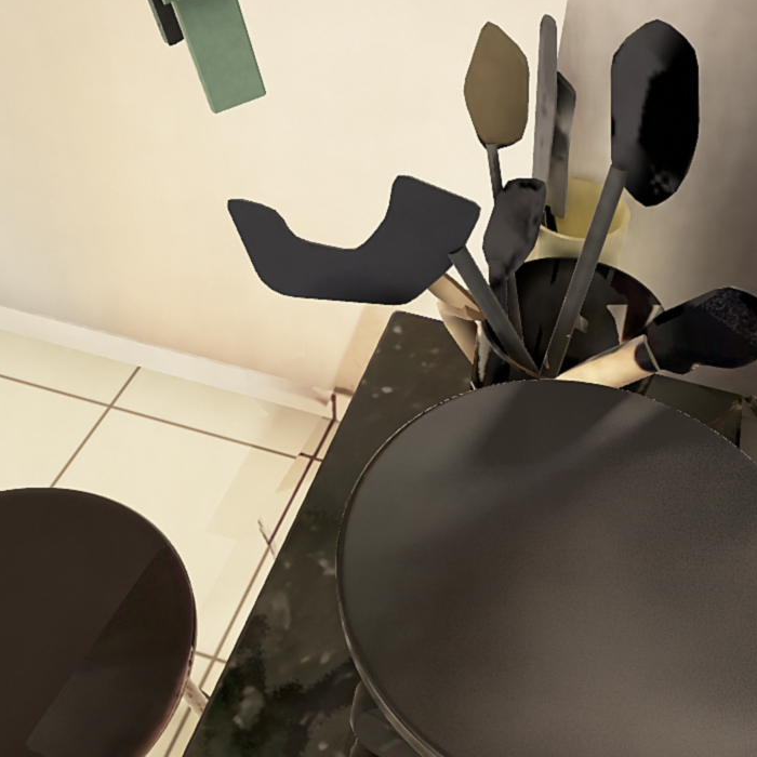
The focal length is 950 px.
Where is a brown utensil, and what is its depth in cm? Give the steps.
Pixel: (507, 110)
Edge pixels: (493, 193), (498, 25)
Size in the image = √((498 − 493)² + (193 − 25)²) = 168 px
Real size ≈ 8.8 cm
Distance = focal length × real size ÷ size in the image = 950 × 8.8 ÷ 168 = 49.8 cm
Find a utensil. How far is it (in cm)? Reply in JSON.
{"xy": [726, 328], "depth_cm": 43.8}
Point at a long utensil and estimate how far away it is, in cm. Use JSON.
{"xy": [544, 144], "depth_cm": 56.1}
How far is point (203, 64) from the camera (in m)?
0.363
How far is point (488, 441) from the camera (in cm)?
36.4
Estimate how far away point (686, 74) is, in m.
0.422
